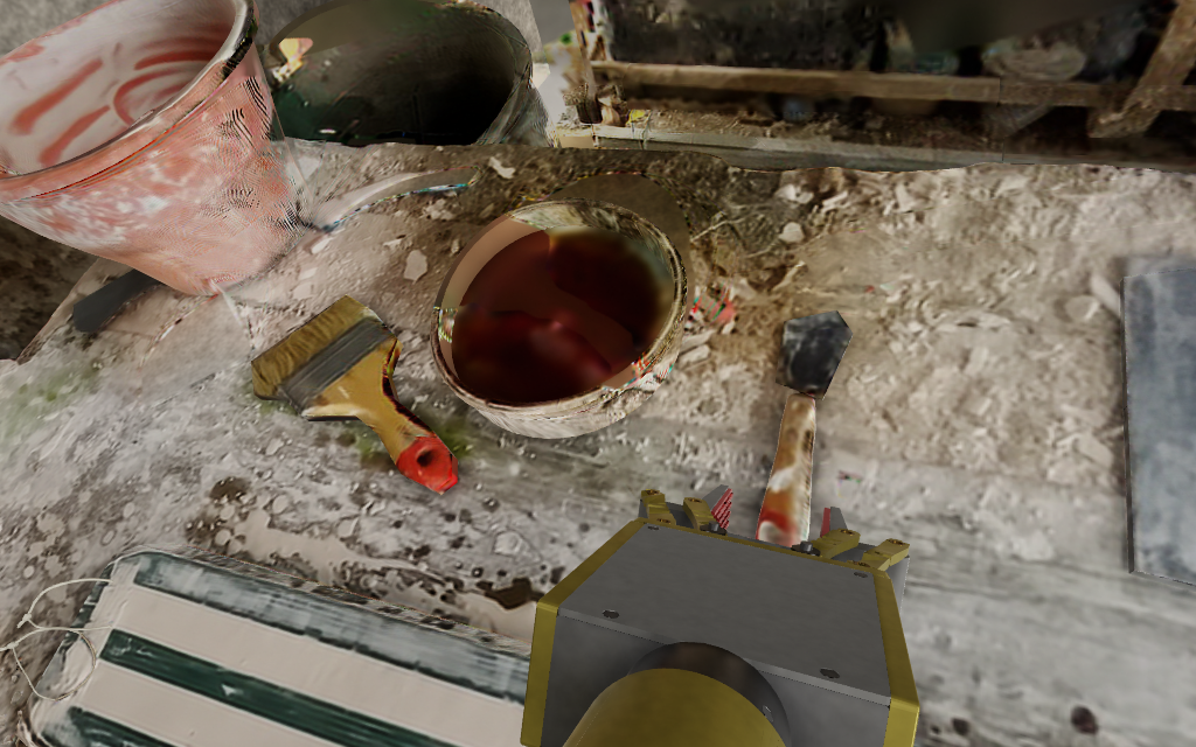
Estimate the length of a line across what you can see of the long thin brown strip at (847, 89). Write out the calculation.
True span ~ 84.1 cm
Edge pixels: (622, 86), (999, 92)
Span in the image = sqrt((999 - 622)**2 + (92 - 86)**2) = 377 px
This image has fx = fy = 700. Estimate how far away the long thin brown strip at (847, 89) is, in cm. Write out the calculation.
Distance = focal length * true span / span in the image = 700 * 84.1 / 377 = 156.2 cm
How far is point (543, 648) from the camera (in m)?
0.179
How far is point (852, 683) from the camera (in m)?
0.157
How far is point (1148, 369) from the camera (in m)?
0.424
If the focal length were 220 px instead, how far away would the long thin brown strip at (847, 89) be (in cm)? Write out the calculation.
Distance = focal length * true span / span in the image = 220 * 84.1 / 377 = 49.1 cm
